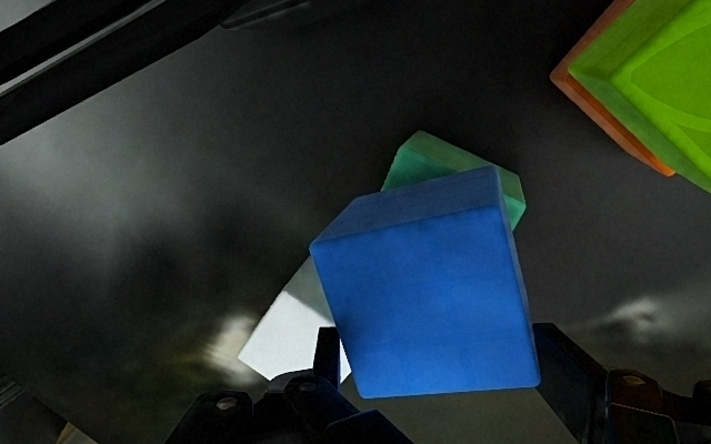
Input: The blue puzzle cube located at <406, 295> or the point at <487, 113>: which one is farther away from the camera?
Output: I think the point at <487, 113>.
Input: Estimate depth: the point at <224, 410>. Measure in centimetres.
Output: 10.4 centimetres.
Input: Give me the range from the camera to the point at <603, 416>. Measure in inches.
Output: It's roughly 4.7 inches from the lens.
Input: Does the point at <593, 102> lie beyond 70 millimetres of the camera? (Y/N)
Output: Y
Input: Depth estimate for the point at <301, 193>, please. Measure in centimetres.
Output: Close to 27.3 centimetres.
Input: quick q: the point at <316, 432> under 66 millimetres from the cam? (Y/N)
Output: N
